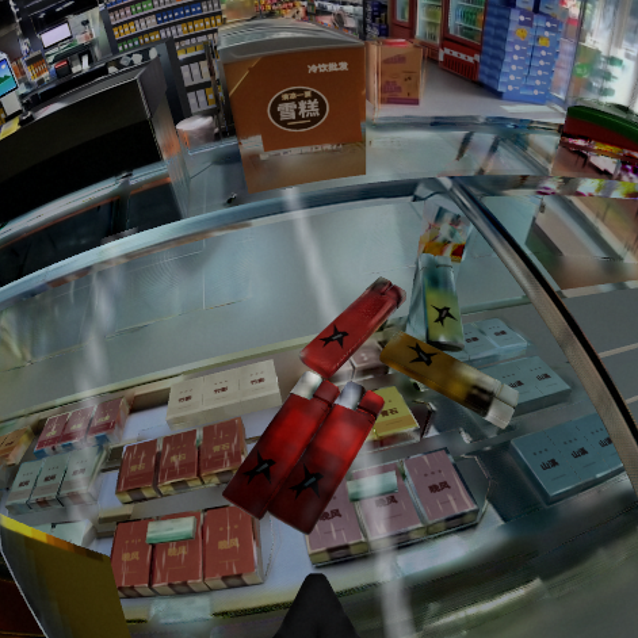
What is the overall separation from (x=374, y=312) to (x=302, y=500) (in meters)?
0.120

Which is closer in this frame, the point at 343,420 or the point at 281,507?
the point at 281,507

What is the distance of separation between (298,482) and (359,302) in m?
0.117

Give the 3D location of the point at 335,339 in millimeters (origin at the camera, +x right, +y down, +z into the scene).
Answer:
(9, 12, 225)

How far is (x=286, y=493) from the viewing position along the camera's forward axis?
0.167m

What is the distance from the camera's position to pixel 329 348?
221 mm

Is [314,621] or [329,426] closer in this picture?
[314,621]

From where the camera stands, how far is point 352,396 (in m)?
0.199

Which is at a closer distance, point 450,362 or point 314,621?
point 314,621

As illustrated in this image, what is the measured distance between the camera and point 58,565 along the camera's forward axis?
11.3 cm

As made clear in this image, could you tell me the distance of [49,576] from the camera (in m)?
0.103

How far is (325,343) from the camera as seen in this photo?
0.733 ft

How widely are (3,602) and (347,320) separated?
227 millimetres

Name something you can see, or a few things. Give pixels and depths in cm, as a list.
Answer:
- red lighter (316, 481): 17.0 cm
- yellow lighter (486, 405): 19.0 cm

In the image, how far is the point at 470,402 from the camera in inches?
7.63

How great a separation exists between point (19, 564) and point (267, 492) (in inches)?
4.49

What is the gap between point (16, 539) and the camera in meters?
0.097

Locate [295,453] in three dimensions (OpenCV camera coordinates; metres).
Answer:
(-0.011, 0.064, 0.181)
